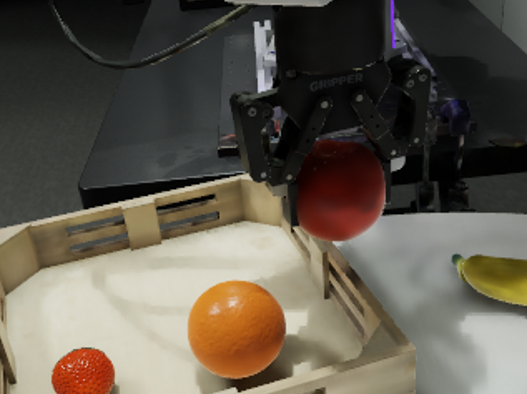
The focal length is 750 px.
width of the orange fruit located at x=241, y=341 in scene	7.0 centimeters
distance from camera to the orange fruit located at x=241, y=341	51.7 centimeters
